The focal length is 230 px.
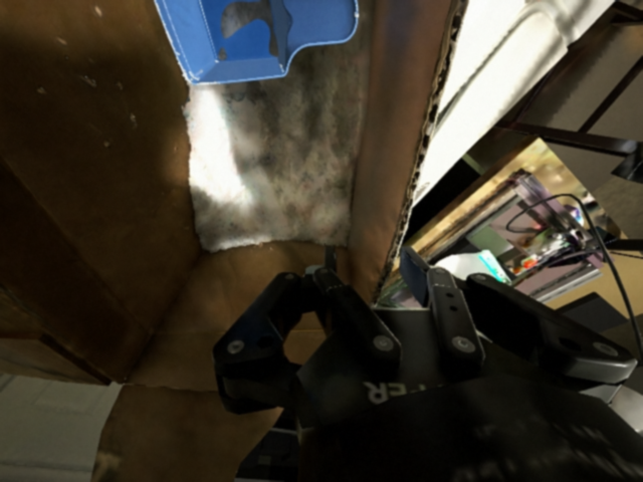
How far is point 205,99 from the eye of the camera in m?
0.214

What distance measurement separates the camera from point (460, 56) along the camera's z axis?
260 millimetres

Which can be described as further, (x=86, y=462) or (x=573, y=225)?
(x=86, y=462)

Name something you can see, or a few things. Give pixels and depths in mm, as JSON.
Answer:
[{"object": "blue scoop", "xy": [190, 33], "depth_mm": 168}, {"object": "white appliance", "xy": [516, 56], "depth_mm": 282}]

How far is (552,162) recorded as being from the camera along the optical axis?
46.0cm

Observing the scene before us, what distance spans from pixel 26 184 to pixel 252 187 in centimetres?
17.2

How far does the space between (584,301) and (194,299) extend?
42.76 inches

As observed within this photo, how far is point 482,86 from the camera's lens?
0.958ft

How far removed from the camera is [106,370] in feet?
0.414

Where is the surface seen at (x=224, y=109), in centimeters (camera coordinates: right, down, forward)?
(-9.4, -12.8, 22.0)

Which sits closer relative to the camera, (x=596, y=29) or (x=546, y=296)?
(x=546, y=296)

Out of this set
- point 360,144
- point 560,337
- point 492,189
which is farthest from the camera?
point 492,189

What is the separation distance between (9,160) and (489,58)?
0.419 metres

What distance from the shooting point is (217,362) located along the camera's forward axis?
73mm

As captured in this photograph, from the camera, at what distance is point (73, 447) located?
2.965ft

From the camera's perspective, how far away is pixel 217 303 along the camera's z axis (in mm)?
181

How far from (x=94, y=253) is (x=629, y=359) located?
224mm

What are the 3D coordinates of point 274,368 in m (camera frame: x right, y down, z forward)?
(-0.016, 0.043, 0.077)
